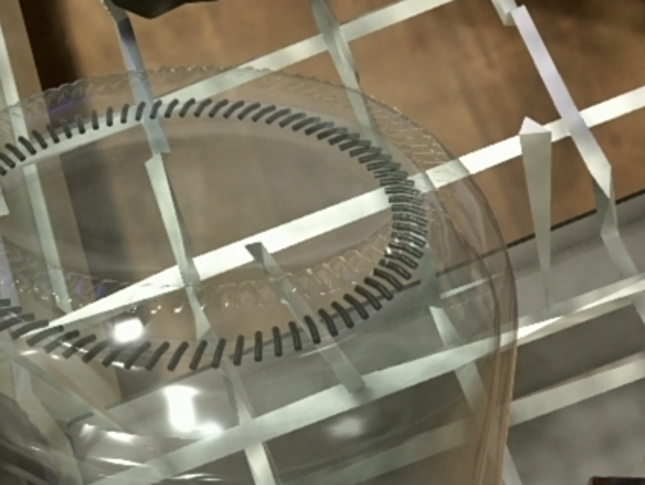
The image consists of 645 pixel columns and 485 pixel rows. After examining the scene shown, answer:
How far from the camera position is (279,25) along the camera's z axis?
3.376 ft

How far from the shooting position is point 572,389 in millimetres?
294

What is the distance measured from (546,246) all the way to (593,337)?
446 millimetres

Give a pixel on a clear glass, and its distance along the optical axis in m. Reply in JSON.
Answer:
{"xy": [121, 455], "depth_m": 0.134}

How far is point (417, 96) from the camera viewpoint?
3.229 feet

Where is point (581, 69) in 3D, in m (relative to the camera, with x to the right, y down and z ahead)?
(0.177, -0.119, 0.965)

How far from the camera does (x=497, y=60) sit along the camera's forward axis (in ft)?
3.219

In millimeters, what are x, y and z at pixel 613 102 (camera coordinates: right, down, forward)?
(62, -30, 299)

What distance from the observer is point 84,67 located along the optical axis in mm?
1052

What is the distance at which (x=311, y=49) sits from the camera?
1.100 ft

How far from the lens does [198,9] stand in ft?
3.441

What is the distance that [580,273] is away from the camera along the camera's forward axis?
0.688 metres
